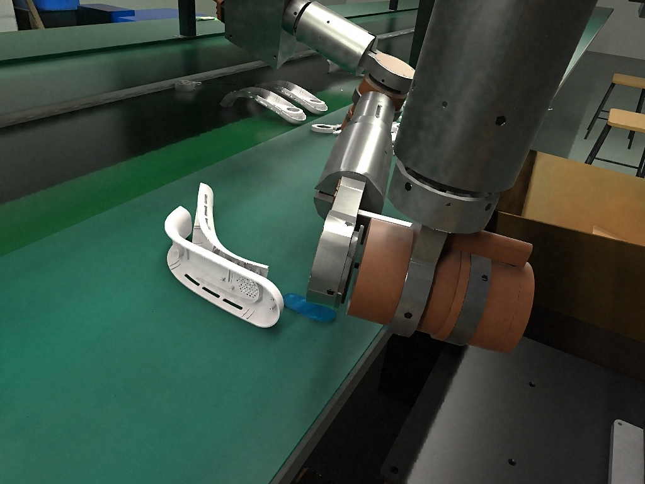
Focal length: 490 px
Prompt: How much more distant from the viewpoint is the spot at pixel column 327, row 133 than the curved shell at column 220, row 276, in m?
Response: 0.47

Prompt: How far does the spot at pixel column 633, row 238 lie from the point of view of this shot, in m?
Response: 1.27

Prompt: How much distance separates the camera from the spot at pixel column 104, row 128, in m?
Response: 0.93

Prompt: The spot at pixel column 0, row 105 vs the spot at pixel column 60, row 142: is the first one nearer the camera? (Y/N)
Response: N

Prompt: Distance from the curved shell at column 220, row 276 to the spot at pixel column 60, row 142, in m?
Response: 0.55

